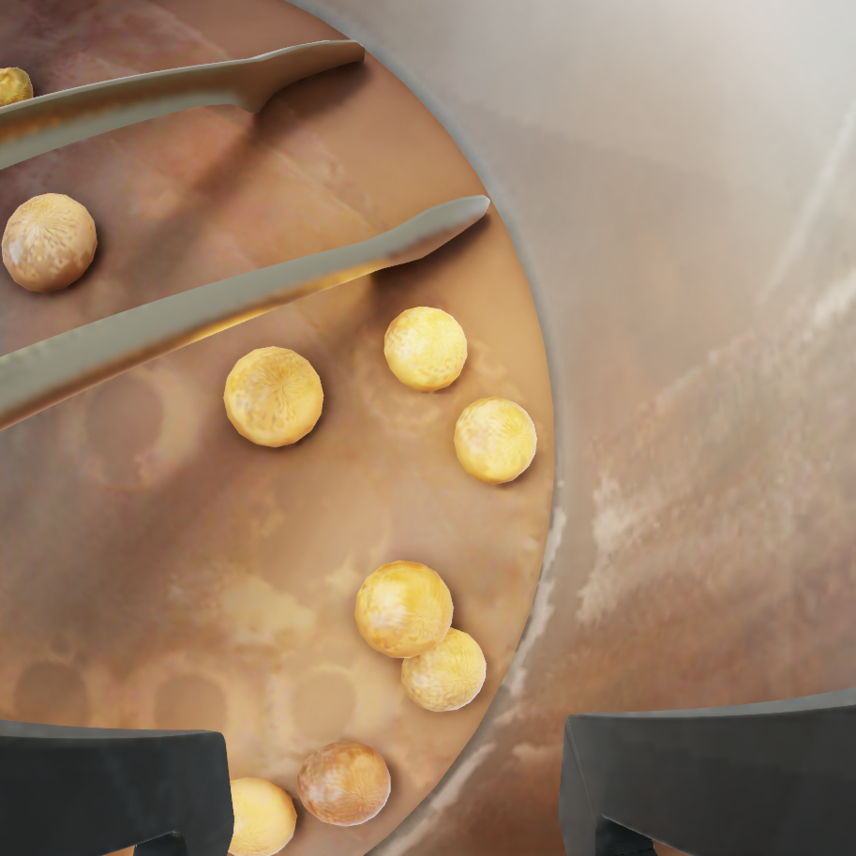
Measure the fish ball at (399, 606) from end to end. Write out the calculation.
Actual size ≈ 2.6 cm
Opposite edges: (360, 587), (447, 630)
Size in the image = √((447 − 360)² + (630 − 587)²) = 97 px
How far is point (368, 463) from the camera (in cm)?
15.5
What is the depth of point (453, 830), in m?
0.128
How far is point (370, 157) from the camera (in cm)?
17.2
